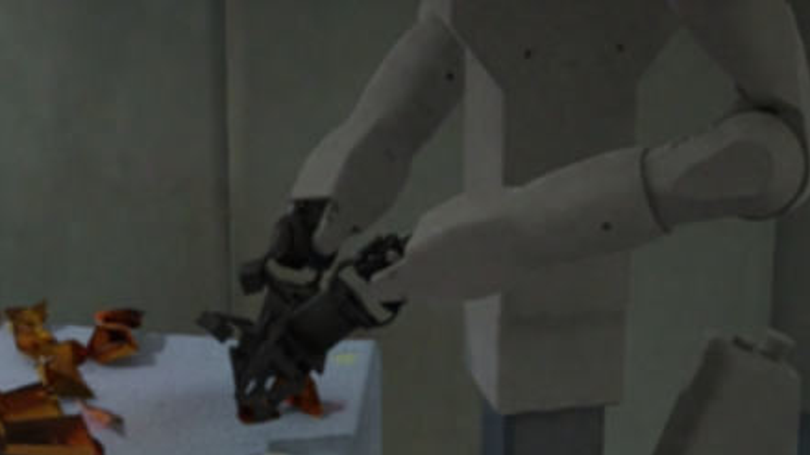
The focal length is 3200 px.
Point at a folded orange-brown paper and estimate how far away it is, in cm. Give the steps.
Position in the image: (119, 343)
Opposite edges: (87, 350), (131, 333)
Size in pixels = sqrt((131 - 87)**2 + (350 - 333)**2) = 47 px
Real size ~ 6.1 cm
Distance from the camera = focal length * real size / size in pixels = 3200 * 6.1 / 47 = 415.3 cm
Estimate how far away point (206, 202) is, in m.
4.590
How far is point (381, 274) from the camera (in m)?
3.429
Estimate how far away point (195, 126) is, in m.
4.541
